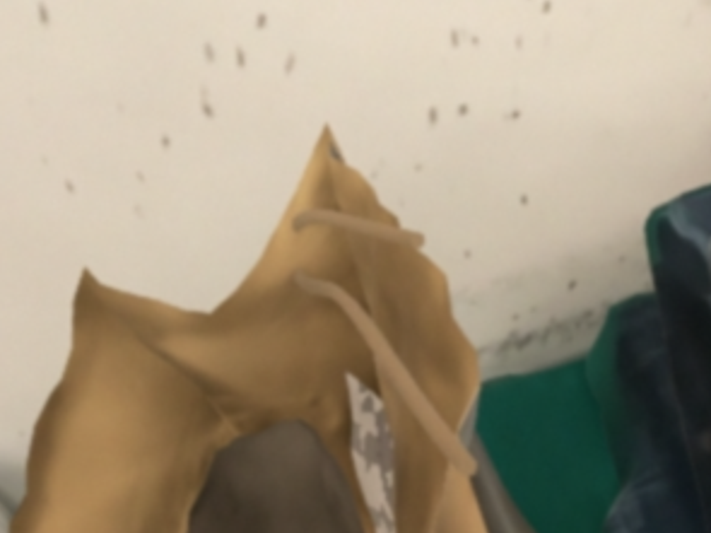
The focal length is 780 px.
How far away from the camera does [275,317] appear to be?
0.637 ft

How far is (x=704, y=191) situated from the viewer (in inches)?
13.76

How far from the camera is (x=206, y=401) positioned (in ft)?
0.786

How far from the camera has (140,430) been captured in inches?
7.99

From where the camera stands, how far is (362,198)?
0.557 feet

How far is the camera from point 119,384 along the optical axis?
0.636 ft

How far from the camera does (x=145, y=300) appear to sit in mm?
178

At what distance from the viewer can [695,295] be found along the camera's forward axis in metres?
0.328

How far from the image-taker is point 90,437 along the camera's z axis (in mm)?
180
